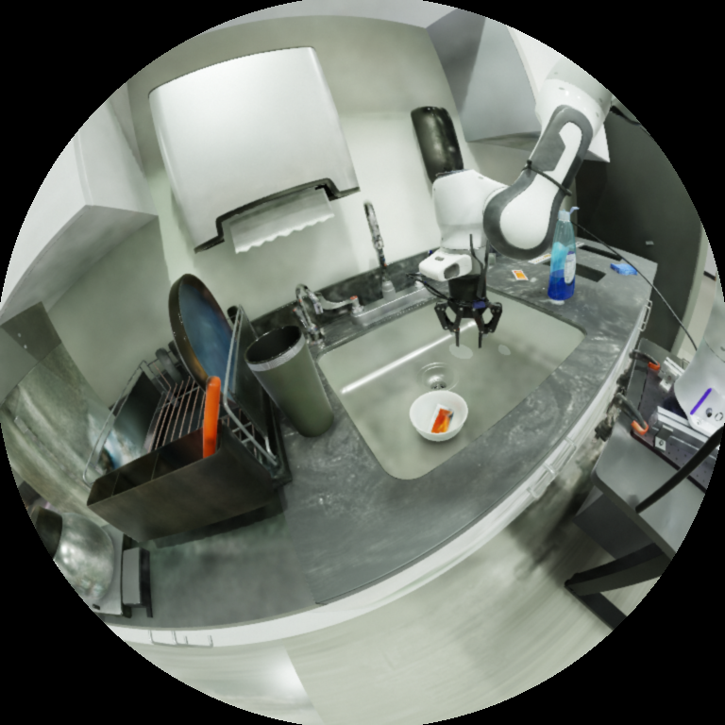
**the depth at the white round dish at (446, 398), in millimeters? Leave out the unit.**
527

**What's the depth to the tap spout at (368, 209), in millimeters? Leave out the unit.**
440

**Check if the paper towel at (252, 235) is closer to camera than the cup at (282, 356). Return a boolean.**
False

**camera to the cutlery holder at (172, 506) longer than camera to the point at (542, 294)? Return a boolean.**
False

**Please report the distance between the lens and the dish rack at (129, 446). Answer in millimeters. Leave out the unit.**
323

